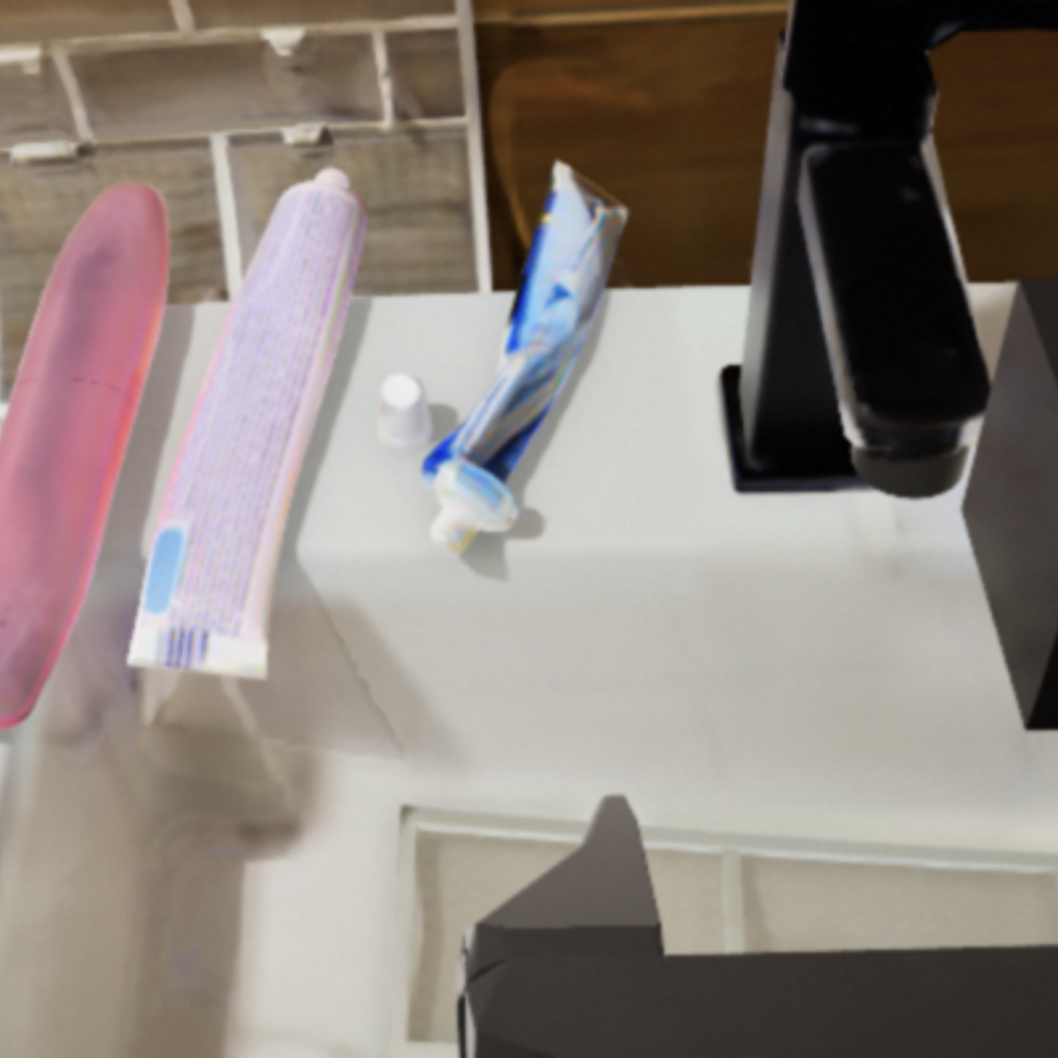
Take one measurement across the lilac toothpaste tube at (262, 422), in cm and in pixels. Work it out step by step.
Actual size: about 3.4 cm
Endpoints: (193, 407), (311, 434)
Size in the image = sqrt((311 - 193)^2 + (434 - 407)^2) = 121 px
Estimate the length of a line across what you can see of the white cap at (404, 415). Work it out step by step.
Actual size: about 2.1 cm
Endpoints: (404, 375), (404, 452)
Size in the image = 452 - 375 = 77 px
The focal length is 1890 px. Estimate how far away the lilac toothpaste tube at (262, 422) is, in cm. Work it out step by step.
Depth = focal length * actual size / size in the image = 1890 * 3.4 / 121 = 53.1 cm
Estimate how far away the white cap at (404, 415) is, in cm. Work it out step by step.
Depth = focal length * actual size / size in the image = 1890 * 2.1 / 77 = 51.5 cm
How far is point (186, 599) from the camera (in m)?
0.493
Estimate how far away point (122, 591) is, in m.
0.514
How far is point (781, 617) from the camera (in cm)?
50.4
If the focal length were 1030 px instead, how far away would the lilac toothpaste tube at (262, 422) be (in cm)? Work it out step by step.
Depth = focal length * actual size / size in the image = 1030 * 3.4 / 121 = 28.9 cm
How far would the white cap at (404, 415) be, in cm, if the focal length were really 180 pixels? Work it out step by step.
Depth = focal length * actual size / size in the image = 180 * 2.1 / 77 = 4.9 cm
